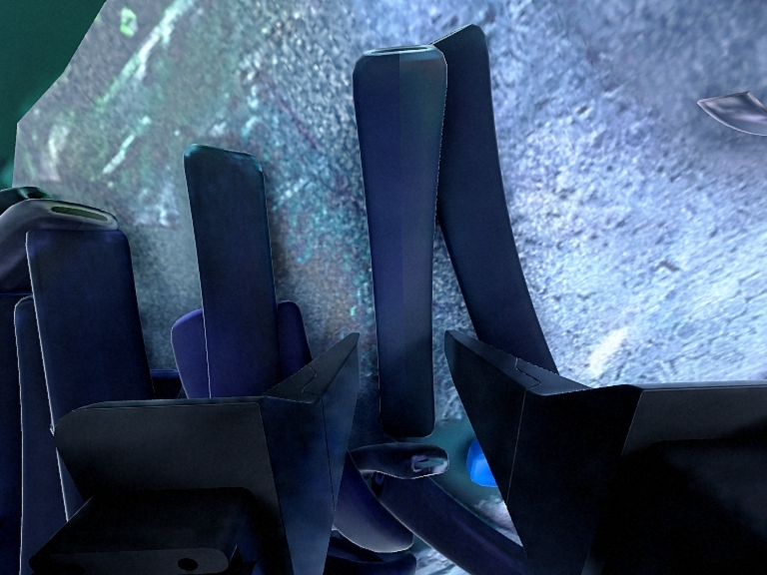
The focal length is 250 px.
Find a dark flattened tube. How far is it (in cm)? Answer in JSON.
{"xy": [402, 294], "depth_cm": 10.3}
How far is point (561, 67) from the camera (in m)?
0.09
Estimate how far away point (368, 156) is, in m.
0.07
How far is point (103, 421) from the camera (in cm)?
3.3
